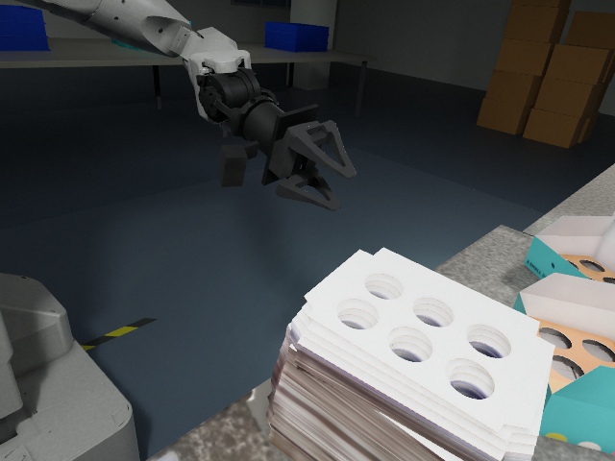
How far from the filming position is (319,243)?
2.10 m

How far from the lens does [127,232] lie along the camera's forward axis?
2033 mm

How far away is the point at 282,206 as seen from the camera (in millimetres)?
2461

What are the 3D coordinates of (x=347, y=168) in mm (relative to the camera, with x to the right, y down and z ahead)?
(45, -70, 480)

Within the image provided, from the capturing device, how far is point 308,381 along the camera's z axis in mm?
405

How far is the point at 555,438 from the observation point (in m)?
0.47

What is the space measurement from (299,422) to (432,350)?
0.476ft

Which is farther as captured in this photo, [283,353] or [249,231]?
[249,231]

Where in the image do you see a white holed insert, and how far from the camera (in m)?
(517, 381), 0.377 m

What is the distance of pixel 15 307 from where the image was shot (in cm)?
91.2

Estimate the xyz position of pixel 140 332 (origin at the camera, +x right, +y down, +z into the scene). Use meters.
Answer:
(-0.569, 0.349, 1.446)

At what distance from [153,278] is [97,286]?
0.21 m

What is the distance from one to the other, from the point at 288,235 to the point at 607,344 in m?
1.64

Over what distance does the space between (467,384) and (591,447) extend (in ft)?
0.68

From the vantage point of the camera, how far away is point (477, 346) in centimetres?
42.6

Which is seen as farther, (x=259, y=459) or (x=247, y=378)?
(x=247, y=378)

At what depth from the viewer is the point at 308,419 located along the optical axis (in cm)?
40.2

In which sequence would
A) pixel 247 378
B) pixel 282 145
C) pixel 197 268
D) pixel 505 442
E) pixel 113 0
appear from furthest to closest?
pixel 197 268 > pixel 247 378 > pixel 113 0 > pixel 282 145 > pixel 505 442
